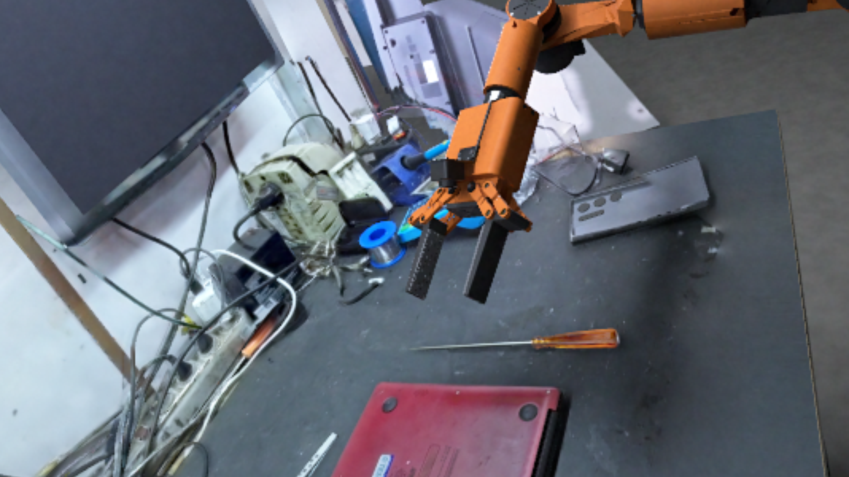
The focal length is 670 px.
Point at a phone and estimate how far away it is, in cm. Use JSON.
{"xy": [636, 207], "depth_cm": 84.4}
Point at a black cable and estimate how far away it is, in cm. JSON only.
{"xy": [188, 288], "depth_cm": 92.3}
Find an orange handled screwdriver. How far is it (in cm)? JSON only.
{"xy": [612, 341], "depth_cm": 67.5}
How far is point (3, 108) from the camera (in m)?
0.718
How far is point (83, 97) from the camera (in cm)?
80.1
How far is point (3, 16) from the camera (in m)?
0.734
